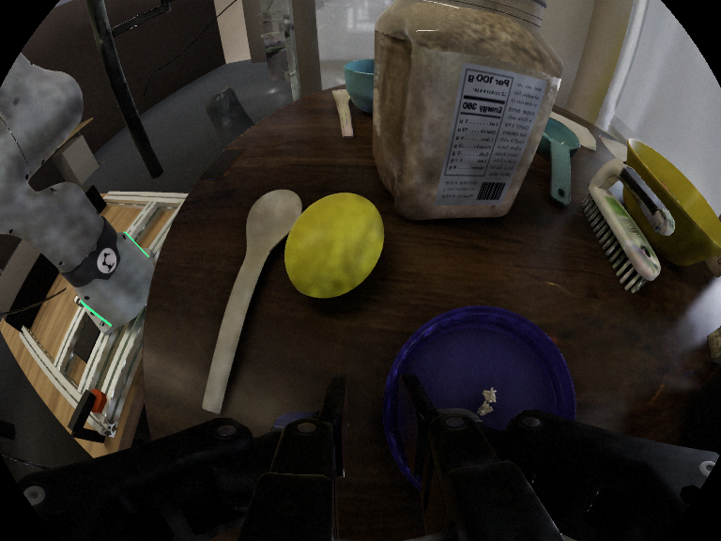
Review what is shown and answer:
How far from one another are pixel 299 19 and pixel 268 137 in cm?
155.0

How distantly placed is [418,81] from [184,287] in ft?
0.572

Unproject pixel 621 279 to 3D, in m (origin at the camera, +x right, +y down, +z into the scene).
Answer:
(0.203, 0.007, 0.150)

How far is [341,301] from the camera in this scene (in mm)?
147

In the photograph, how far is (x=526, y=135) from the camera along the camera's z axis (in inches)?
4.95

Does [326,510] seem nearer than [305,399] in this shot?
Yes

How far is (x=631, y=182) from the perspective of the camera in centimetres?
13.5

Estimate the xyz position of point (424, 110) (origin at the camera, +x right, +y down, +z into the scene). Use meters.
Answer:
(0.031, -0.077, 0.116)

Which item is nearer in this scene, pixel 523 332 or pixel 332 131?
pixel 523 332

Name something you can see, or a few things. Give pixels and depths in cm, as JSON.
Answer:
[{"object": "small utensil", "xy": [340, 95], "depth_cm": 30.2}, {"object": "small teal measuring cup", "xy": [554, 145], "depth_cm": 21.7}, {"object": "scrub brush", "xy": [637, 264], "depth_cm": 13.1}, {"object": "lemon", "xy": [337, 264], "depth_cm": 11.7}, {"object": "large wooden spoon", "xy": [273, 216], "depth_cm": 18.2}]

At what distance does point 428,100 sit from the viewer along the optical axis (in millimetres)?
111

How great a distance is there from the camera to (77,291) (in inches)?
11.01

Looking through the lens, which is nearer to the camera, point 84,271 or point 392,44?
point 392,44

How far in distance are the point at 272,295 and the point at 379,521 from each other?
0.126 m

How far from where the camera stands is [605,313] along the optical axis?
0.137 m

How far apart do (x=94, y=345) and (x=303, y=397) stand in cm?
50.5

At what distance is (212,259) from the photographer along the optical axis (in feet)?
0.536

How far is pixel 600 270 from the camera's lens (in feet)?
0.518
